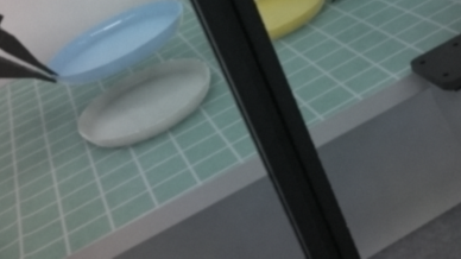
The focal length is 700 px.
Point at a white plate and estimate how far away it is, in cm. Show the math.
Pixel: (156, 84)
Edge pixels: (82, 135), (208, 72)
Size in the image = sqrt((208 - 82)^2 + (135 - 72)^2) = 141 px
Physical size ≈ 18.0 cm
Depth = focal length * physical size / size in the image = 700 * 18.0 / 141 = 89.4 cm
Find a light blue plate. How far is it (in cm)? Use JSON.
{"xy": [108, 44], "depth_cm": 89.9}
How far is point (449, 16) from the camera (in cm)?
82.0
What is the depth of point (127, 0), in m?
1.249
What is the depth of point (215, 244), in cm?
144.1
